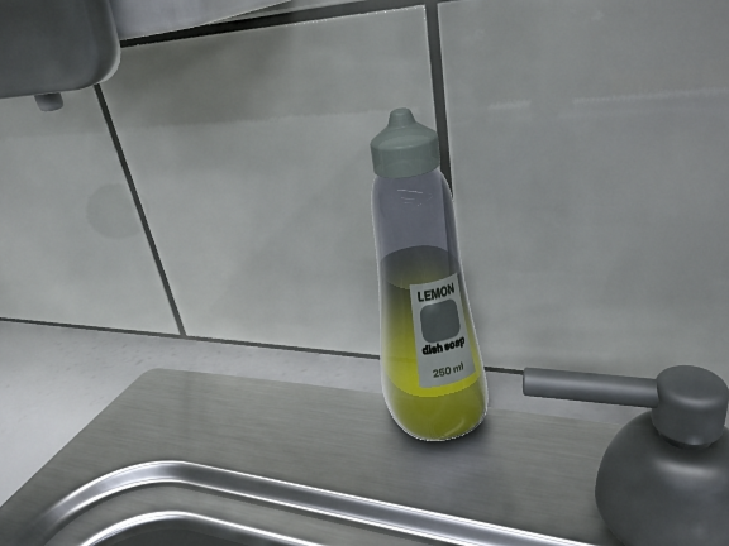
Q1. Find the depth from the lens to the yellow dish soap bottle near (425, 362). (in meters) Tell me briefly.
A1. 0.274 metres from the camera.

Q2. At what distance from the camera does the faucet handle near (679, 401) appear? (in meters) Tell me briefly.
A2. It's about 0.212 metres away.

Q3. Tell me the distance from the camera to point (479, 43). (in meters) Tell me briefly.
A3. Close to 0.261 metres.

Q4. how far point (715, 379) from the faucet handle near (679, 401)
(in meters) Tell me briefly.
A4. Best guess: 0.017 metres.

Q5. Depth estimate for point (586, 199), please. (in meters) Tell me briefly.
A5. It's roughly 0.279 metres from the lens.

